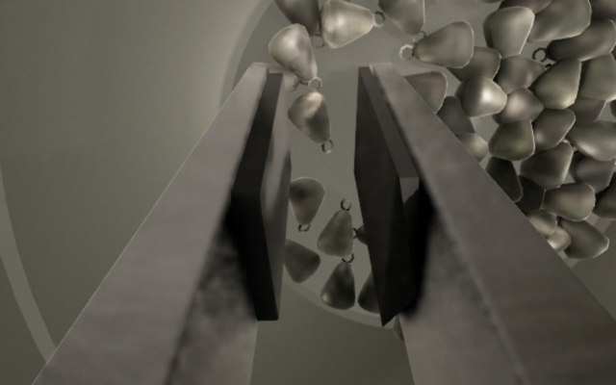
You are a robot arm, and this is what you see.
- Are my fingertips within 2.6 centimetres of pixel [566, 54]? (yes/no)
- No
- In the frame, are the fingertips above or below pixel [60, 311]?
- Above
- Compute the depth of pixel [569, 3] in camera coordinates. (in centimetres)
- 6.5 centimetres
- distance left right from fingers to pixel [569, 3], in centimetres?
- Right by 4.7 centimetres
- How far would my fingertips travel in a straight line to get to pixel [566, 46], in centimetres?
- 5.3 centimetres
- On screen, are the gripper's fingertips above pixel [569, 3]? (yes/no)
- No
